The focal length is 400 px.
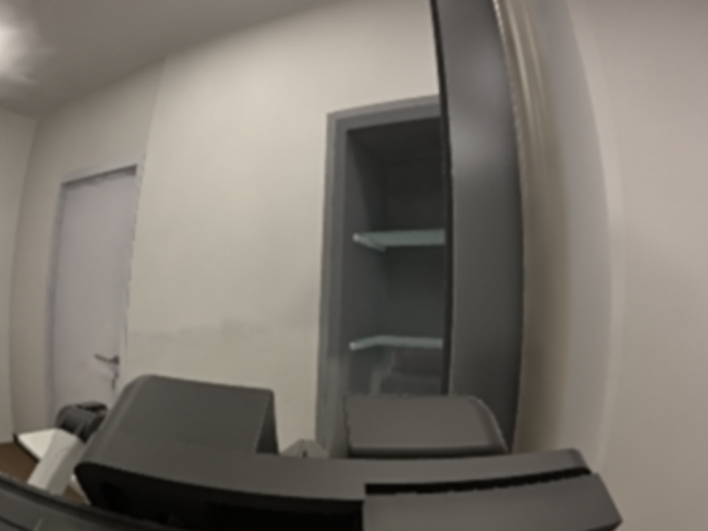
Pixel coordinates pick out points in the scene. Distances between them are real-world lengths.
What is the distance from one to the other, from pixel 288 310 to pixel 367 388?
57.4 cm

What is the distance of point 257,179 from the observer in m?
1.490

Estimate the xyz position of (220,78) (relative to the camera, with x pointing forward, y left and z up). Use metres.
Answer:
(1.632, 0.597, 0.855)

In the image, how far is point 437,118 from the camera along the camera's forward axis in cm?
72.7

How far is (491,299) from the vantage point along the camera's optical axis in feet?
0.566

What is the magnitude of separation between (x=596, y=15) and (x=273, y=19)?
1.335m

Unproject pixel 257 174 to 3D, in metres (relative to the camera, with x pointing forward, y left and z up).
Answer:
(1.492, 0.369, 0.351)

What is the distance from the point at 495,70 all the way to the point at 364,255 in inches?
27.53

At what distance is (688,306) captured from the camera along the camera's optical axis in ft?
2.982

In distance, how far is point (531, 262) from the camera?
148mm

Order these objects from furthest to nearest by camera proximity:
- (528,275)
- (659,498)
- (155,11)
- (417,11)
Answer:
(155,11)
(417,11)
(659,498)
(528,275)

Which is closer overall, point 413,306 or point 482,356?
point 482,356

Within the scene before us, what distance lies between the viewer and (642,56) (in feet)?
3.259

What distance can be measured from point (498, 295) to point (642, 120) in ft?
4.179

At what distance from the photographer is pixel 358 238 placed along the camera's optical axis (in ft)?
2.706

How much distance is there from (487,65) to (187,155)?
1.726 m

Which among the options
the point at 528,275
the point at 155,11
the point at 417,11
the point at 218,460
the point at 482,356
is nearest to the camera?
the point at 218,460

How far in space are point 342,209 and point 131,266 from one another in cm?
140.5

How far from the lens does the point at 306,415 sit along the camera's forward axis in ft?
4.337

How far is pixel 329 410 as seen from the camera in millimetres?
752

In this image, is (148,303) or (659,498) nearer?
(659,498)

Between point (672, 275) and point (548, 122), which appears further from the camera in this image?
point (672, 275)

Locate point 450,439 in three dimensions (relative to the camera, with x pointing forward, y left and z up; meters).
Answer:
(0.043, -0.011, -0.020)
